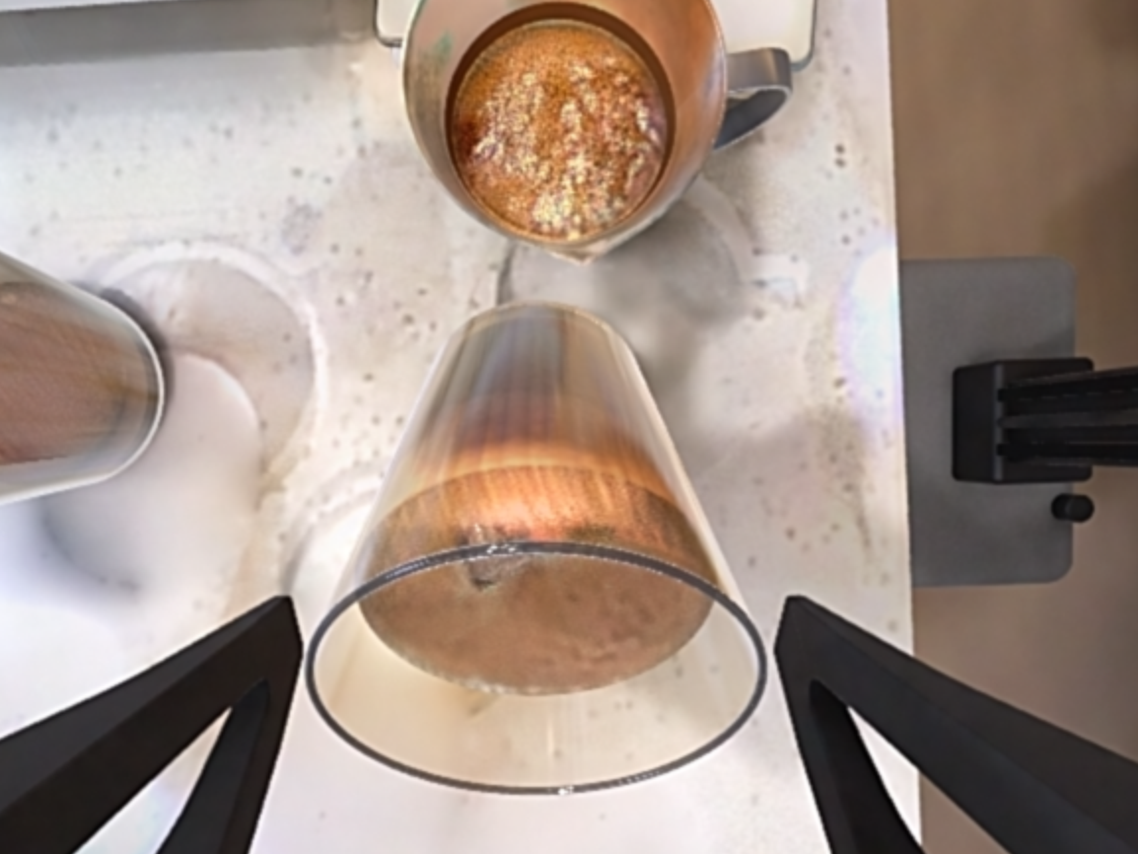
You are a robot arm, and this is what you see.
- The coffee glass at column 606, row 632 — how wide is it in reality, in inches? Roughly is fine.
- 3 in.
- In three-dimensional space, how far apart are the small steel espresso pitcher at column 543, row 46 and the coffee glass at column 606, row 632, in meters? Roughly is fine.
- 0.15 m.
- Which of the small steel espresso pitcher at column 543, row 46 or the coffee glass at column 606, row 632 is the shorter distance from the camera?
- The coffee glass.
